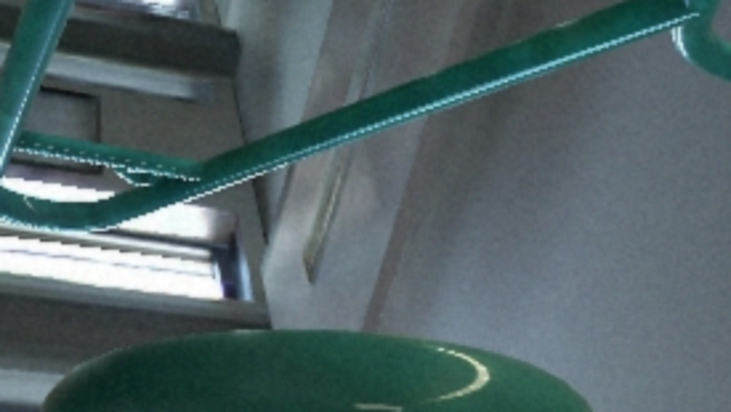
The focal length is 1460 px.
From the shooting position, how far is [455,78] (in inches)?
13.17

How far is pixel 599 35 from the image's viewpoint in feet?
1.003

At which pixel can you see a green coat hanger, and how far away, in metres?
[144, 397], 0.107 metres

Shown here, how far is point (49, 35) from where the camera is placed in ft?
1.051

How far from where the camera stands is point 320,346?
105 millimetres

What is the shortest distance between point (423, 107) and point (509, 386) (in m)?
0.239

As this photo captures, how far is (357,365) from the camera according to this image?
10.4 cm

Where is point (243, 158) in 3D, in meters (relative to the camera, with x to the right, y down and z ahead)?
(-0.032, -0.013, 0.389)

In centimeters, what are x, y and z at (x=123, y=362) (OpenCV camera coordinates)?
(-1.7, 1.1, 10.9)

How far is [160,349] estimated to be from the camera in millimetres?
108

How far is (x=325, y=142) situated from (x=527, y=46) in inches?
2.72

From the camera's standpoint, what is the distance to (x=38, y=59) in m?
0.332

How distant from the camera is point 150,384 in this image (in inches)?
4.20
